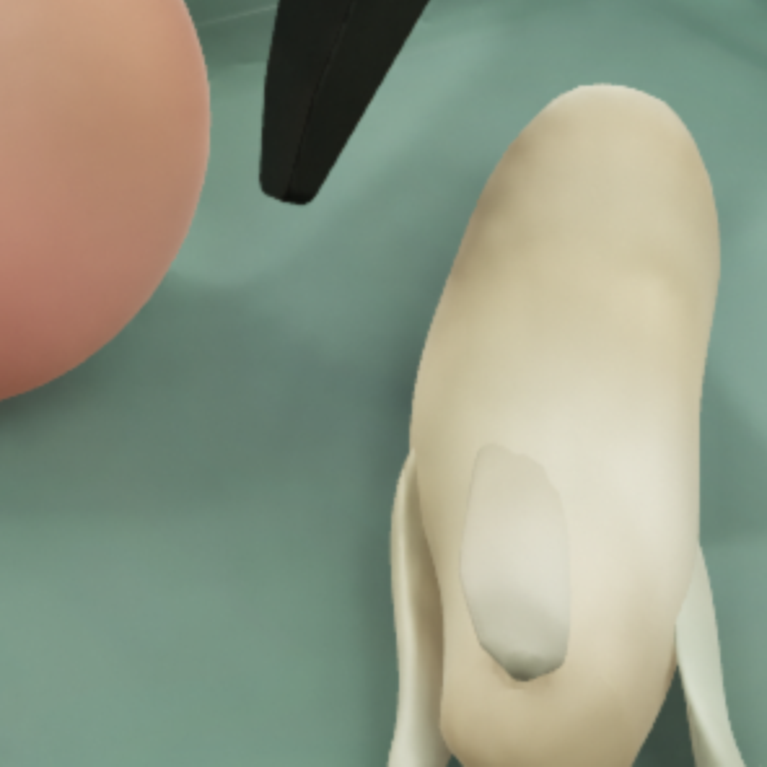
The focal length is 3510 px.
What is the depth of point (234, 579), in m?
0.43
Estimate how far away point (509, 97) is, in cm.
55.6
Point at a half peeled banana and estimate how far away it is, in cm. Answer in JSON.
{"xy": [516, 602], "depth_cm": 38.6}
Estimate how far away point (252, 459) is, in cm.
45.4
